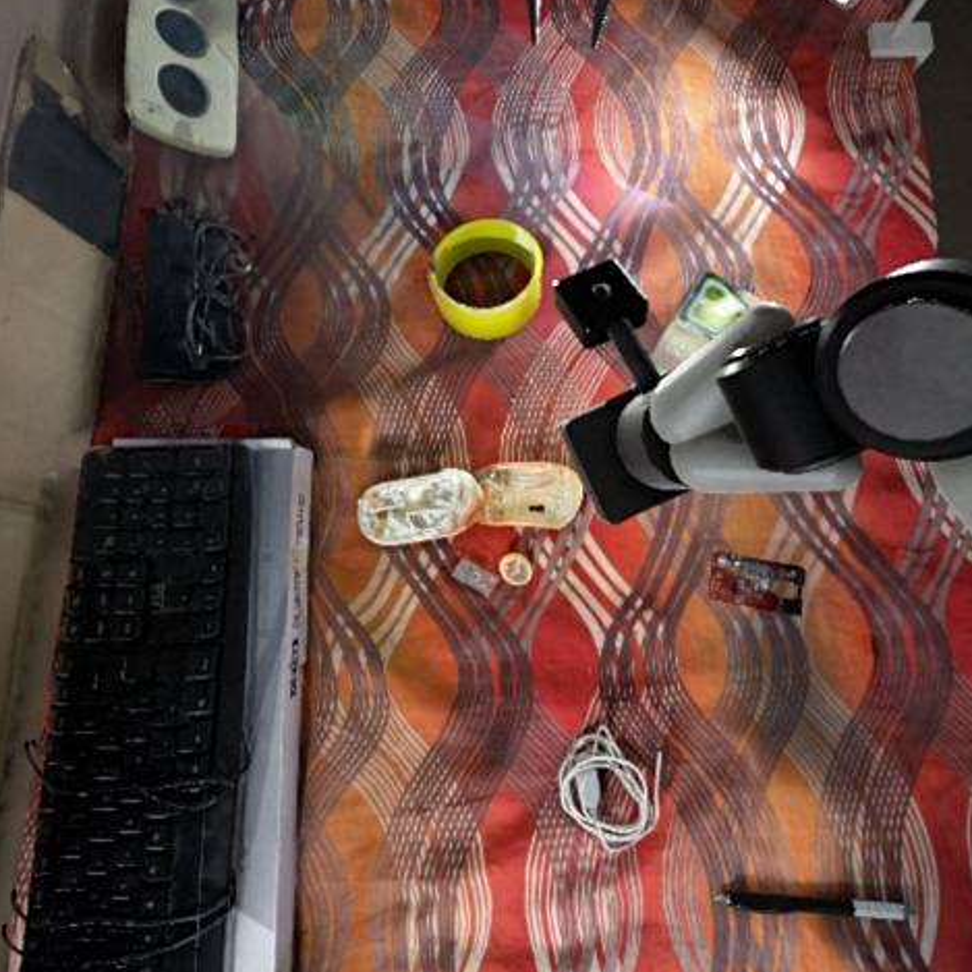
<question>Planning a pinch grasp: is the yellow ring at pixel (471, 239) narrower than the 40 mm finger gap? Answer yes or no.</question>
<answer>No.</answer>
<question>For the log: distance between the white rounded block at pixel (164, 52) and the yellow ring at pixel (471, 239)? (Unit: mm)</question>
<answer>334 mm.</answer>
